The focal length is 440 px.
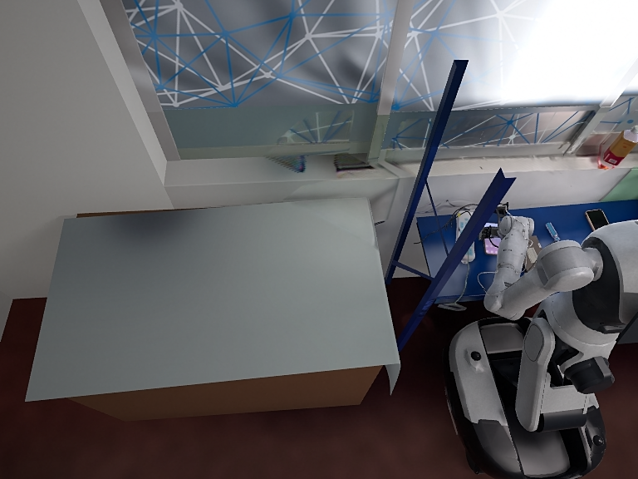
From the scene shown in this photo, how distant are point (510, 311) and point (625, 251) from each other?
0.383 meters

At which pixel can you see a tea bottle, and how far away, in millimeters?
(621, 144), 1734 millimeters

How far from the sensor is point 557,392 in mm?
1677

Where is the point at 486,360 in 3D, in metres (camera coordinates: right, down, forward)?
(0.767, 0.554, 2.015)

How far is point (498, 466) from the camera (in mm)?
1827

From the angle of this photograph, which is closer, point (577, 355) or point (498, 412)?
point (577, 355)

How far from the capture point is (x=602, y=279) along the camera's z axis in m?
1.233

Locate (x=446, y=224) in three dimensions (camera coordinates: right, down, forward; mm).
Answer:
(552, -63, 1903)

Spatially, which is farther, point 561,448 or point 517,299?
point 561,448

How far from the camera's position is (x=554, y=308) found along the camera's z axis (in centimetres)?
153.9

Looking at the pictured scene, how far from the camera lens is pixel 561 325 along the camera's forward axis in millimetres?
1501

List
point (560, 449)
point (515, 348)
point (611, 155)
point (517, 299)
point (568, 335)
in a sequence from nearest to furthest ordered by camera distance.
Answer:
point (517, 299)
point (568, 335)
point (611, 155)
point (560, 449)
point (515, 348)

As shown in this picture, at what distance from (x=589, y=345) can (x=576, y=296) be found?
20.4cm

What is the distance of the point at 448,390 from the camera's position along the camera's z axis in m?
2.126

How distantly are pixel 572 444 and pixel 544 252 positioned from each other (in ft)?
3.776

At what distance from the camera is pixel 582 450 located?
1.855 m

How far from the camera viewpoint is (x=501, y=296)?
1.455 m

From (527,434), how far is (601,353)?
27.57 inches
